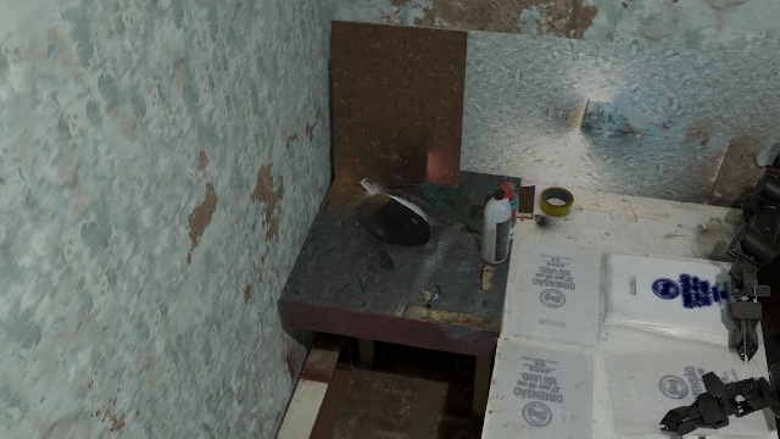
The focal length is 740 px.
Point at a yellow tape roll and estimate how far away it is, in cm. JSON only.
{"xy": [556, 209], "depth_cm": 264.4}
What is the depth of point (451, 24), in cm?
244.5
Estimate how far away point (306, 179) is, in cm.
260.1
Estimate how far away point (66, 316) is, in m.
1.331
